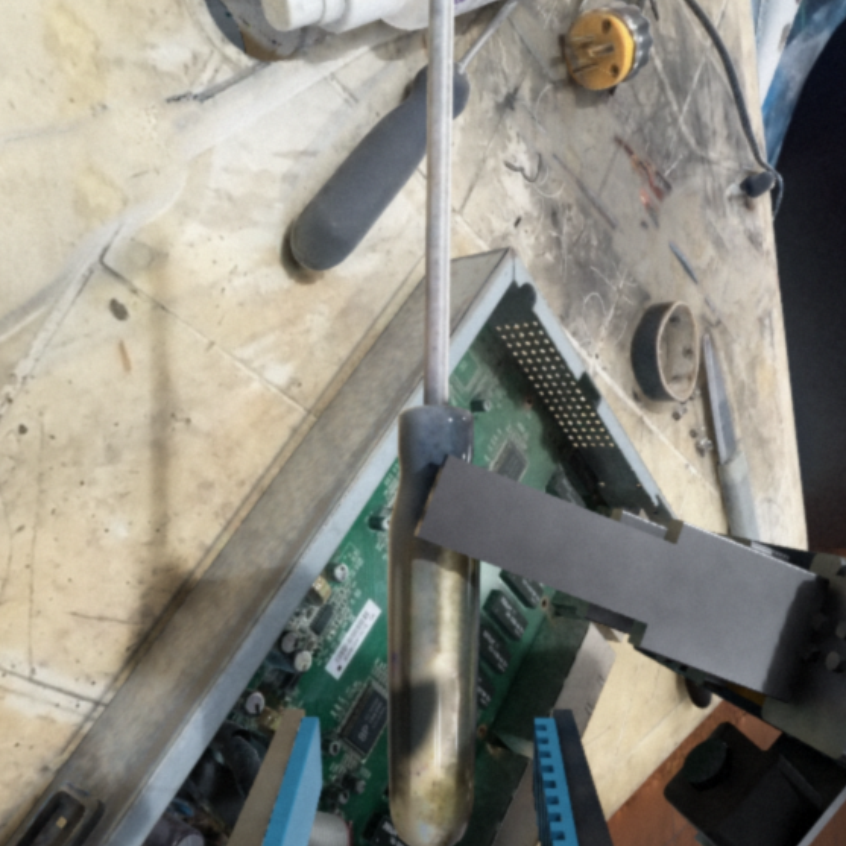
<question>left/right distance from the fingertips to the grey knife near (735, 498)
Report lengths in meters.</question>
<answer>right by 0.179 meters</answer>
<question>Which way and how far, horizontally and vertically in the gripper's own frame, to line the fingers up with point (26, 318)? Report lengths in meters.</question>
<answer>left by 0.116 meters; up by 0.072 meters</answer>
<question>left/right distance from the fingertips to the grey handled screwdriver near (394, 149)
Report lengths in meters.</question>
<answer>left by 0.018 meters</answer>
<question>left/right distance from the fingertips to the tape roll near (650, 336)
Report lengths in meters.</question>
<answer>right by 0.109 meters</answer>
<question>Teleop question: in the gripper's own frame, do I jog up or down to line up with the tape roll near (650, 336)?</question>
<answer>up</answer>
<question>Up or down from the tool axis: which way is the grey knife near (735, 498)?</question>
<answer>down</answer>
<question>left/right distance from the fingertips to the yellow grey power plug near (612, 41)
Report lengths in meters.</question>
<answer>right by 0.079 meters</answer>
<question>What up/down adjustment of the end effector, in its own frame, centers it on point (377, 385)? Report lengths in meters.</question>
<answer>up by 0.042 meters</answer>
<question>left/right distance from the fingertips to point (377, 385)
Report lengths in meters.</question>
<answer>left by 0.024 meters</answer>
